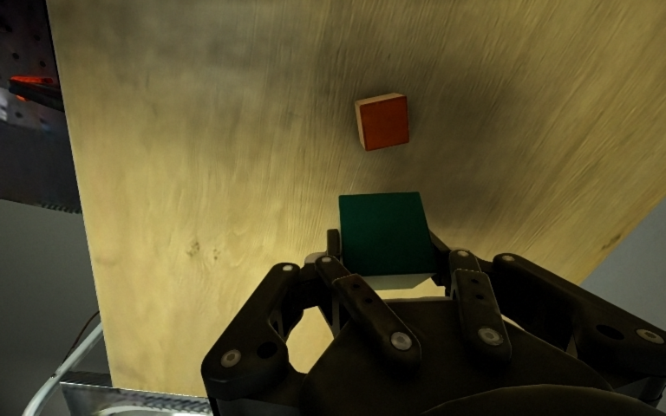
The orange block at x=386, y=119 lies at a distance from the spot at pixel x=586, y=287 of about 82.0 cm.
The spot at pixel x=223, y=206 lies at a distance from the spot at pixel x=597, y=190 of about 43.2 cm.
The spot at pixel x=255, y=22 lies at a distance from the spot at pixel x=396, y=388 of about 25.9 cm.
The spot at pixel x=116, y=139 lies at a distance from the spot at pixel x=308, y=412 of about 30.0 cm.
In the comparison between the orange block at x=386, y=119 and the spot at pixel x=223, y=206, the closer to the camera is the orange block at x=386, y=119.
